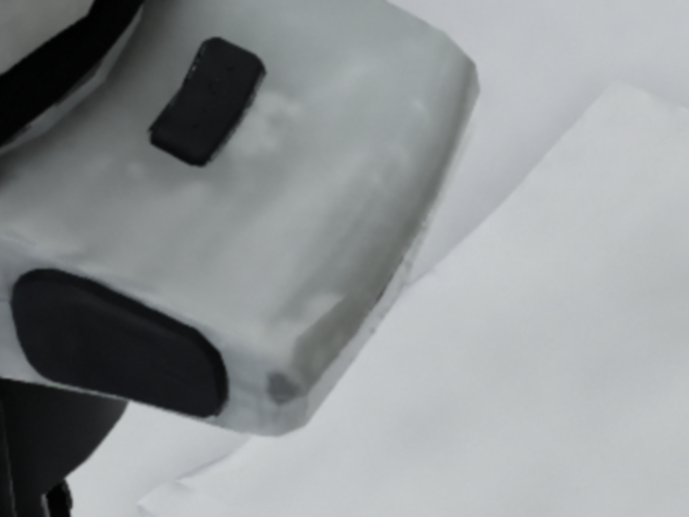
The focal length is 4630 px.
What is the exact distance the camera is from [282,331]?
0.617 m

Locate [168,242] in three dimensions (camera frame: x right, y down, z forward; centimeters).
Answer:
(-2.4, -0.2, 62.0)

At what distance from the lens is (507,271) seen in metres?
1.056

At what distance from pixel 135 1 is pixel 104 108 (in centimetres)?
1.5

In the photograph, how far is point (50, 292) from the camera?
24.43 inches

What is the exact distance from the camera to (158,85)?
0.633 m

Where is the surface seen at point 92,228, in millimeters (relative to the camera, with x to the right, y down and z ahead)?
(-34, -4, 619)

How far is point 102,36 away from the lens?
622 millimetres

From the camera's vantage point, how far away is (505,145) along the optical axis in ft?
3.633

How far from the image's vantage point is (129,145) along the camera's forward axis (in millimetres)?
627

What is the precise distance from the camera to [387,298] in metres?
0.634

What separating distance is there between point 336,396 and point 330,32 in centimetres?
39.8

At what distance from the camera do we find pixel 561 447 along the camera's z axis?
3.332ft

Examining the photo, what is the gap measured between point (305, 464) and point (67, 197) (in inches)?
16.12

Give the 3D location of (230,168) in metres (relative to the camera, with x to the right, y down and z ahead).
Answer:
(-0.015, -0.012, 0.628)
